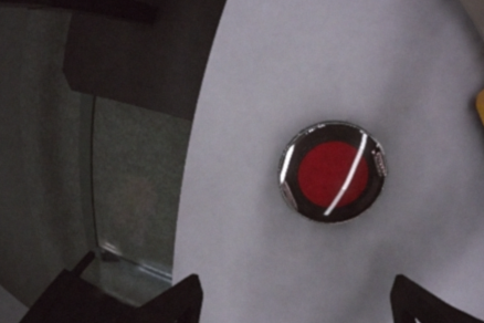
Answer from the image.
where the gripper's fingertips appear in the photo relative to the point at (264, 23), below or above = below
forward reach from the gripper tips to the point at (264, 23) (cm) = 6.3
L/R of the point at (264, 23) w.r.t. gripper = left
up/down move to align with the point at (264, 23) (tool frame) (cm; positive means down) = -11.2
